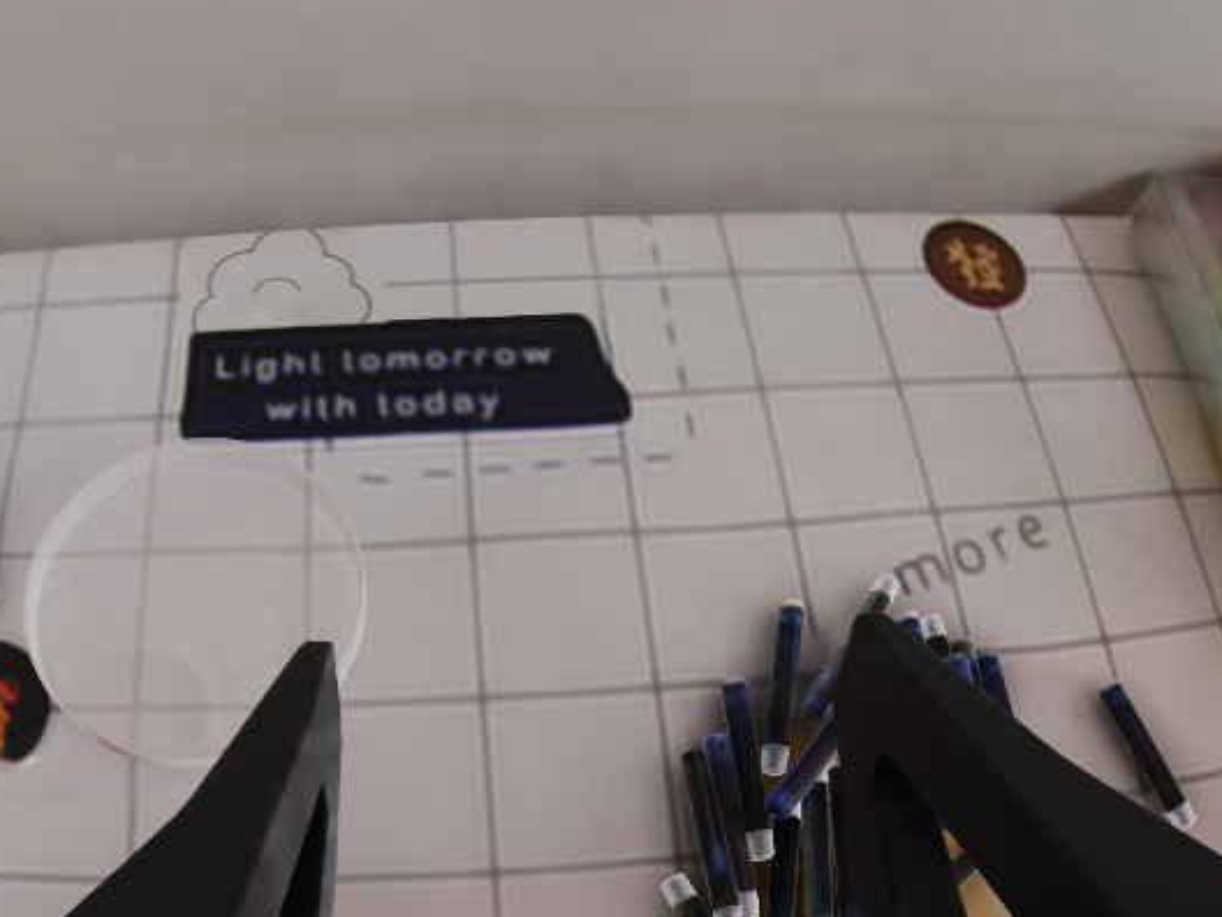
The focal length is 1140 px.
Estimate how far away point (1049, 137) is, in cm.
37.4
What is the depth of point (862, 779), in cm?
11.0
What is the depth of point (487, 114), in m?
0.358
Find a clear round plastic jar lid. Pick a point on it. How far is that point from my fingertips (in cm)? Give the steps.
Where the fingertips would meet: at (594, 670), depth ~ 11.9 cm
Clear round plastic jar lid: at (165, 593), depth ~ 32.2 cm
Ahead = object depth - fingertip depth = 32.2 - 11.9 = 20.3 cm
Right of the fingertips ~ -10.1 cm
Down from the fingertips ~ 2.0 cm
Total distance = sqrt(ahead**2 + right**2 + down**2) = sqrt(20.3**2 + (-10.1)**2 + 2.0**2) = 22.8 cm
